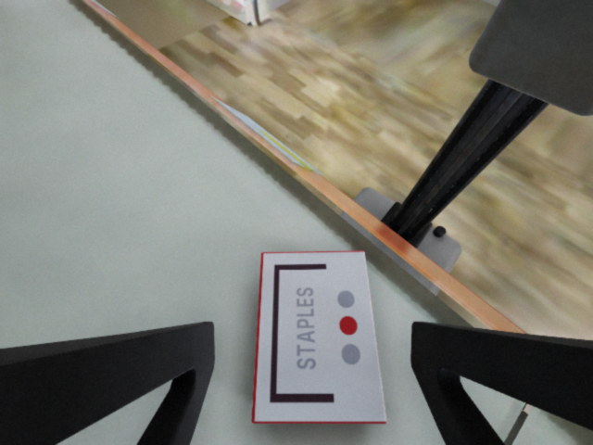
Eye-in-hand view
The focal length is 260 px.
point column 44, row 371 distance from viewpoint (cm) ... 3
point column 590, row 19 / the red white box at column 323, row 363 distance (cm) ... 41
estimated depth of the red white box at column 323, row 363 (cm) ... 8
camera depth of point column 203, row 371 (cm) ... 7
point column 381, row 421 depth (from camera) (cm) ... 7
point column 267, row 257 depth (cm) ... 10
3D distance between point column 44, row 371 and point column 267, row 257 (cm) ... 7
